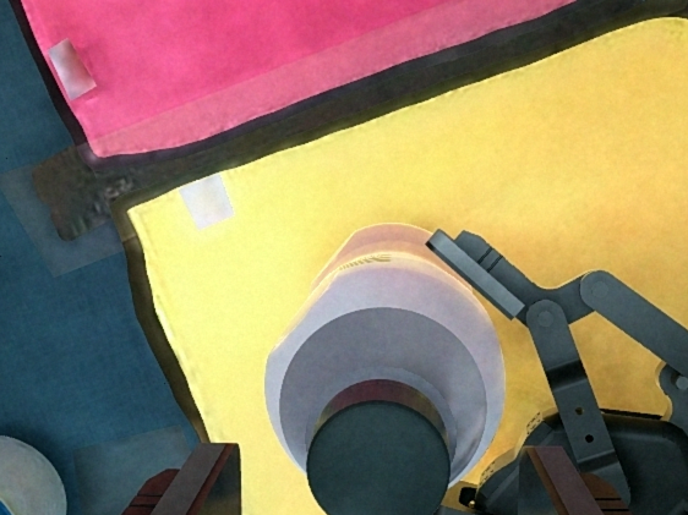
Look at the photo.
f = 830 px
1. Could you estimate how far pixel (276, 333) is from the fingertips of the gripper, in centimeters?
23.4 centimeters
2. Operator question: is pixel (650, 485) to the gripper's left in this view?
Nope
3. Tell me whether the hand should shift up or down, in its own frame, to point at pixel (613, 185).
Up
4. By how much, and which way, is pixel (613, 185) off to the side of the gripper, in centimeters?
Right: 10.1 centimeters
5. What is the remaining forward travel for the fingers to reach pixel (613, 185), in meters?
0.229 meters
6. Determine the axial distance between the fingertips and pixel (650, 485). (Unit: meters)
0.106 meters
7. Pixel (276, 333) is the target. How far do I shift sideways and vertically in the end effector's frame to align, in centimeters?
Left: 4.9 centimeters, down: 2.1 centimeters
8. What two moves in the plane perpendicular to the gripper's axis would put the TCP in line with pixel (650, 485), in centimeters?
Right: 8.4 centimeters, down: 4.2 centimeters
